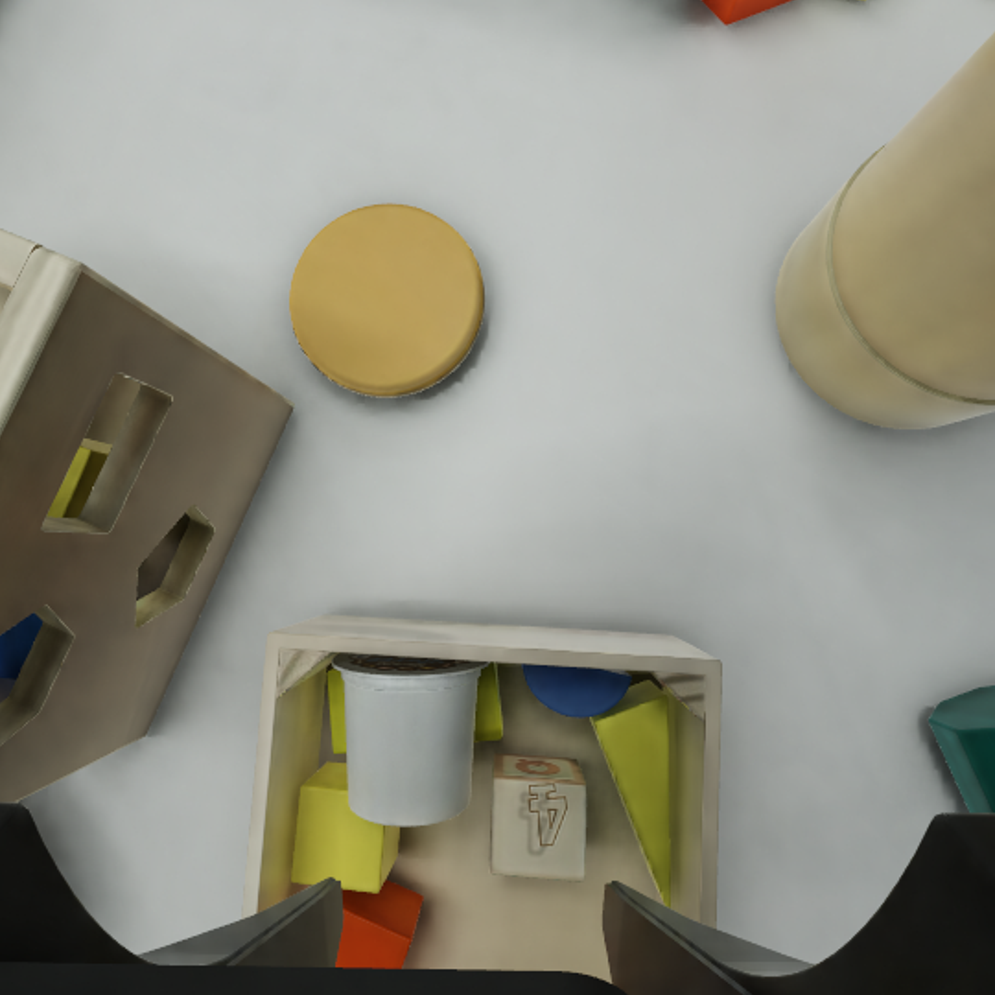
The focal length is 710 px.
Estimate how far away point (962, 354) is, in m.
0.191
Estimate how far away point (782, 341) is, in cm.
26.7
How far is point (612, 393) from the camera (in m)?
0.272
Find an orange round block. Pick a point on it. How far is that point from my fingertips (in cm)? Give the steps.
Where the fingertips would meet: pixel (472, 898), depth ≈ 14.3 cm
Orange round block: pixel (402, 306), depth ≈ 26.4 cm
Forward = object depth − fingertip depth = 26.4 − 14.3 = 12.1 cm
Right of the fingertips ≈ -2.5 cm
Down from the fingertips ≈ -14.7 cm
Distance = √(forward² + right² + down²) = √(12.1² + (-2.5)² + (-14.7)²) = 19.2 cm
